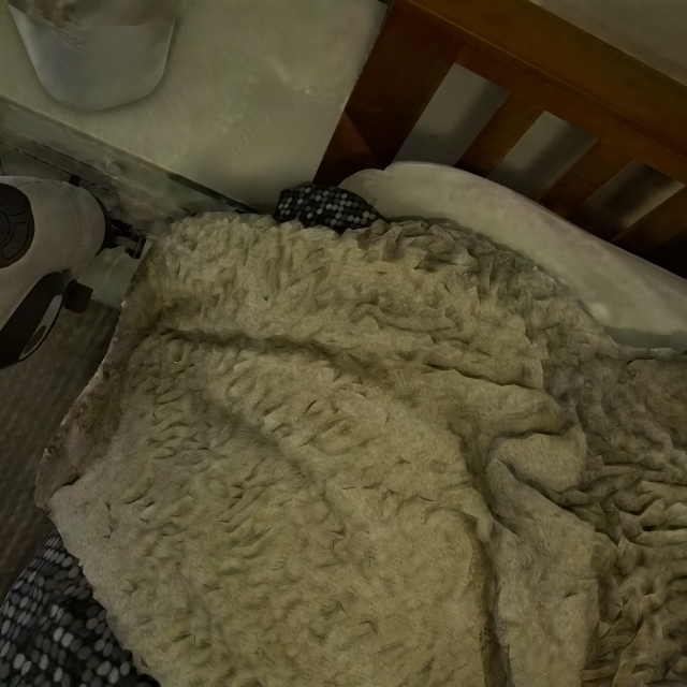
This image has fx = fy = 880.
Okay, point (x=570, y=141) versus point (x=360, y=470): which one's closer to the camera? Point (x=360, y=470).
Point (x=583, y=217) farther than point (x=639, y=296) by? 33.0 cm.
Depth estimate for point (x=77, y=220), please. 81.0 cm.
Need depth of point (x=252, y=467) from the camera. 77.2 cm.
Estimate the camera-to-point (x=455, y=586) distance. 72.4 cm.
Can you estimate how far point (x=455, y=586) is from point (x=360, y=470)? 12.3 cm.
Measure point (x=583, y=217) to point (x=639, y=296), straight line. 35.5 cm.
